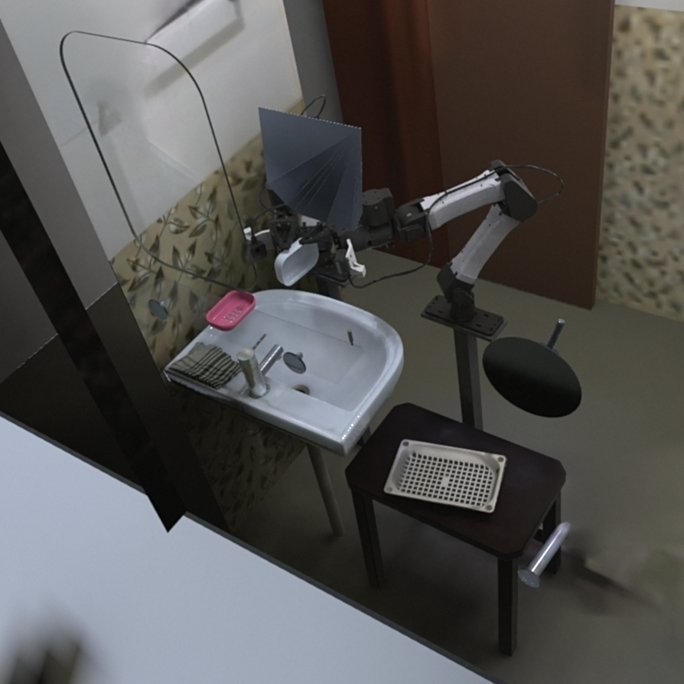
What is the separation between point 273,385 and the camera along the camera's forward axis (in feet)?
6.841

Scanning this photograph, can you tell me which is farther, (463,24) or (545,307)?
(545,307)

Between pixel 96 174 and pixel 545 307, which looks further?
pixel 545 307

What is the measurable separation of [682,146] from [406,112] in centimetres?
96.4

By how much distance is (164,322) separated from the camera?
85.82 inches

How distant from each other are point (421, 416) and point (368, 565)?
49.1cm

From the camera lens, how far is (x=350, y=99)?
3212mm

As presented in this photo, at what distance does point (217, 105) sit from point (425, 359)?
1.396 meters

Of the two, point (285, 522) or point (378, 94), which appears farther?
point (378, 94)

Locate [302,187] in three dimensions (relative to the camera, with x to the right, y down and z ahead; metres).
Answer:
(-0.065, -0.255, 1.403)

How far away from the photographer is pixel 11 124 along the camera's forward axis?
10.379 ft

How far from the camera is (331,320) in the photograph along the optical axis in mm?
2273

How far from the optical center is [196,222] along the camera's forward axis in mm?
2166

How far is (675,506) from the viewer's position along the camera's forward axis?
2563 mm

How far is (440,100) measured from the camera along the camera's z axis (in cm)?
297.8

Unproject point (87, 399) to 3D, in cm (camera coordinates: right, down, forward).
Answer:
(-99.1, 22.5, 331.2)

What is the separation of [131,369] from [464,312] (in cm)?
173.9
